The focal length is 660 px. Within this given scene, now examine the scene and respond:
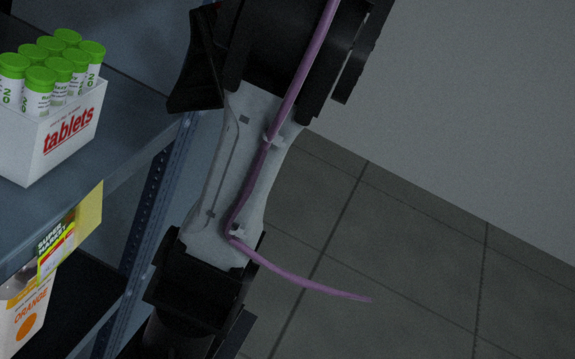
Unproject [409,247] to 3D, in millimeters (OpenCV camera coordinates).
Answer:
(475, 265, 2560)

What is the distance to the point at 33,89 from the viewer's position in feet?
2.280

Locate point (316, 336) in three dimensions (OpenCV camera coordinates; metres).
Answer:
(0.087, 0.476, 1.987)

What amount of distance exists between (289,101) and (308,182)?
2.280 m

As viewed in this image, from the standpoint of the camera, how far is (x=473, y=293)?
8.118ft

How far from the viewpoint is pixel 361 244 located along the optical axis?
245.8cm

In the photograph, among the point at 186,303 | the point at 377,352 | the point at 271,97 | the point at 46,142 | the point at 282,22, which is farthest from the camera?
the point at 377,352

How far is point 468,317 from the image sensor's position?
2.343 meters

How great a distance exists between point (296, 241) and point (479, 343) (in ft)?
2.348

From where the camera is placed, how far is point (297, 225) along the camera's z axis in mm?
2405

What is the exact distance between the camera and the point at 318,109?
405mm

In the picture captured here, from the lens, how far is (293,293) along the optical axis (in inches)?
82.92

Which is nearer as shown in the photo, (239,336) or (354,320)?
(239,336)

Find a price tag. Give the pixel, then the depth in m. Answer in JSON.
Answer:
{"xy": [77, 231], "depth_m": 0.783}

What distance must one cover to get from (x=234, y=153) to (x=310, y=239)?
1924 millimetres

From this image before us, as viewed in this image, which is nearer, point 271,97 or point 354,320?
point 271,97

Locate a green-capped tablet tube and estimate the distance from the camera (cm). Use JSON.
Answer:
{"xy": [33, 106], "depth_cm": 70.8}

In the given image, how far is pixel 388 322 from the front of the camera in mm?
2162

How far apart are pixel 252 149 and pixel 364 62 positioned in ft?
0.359
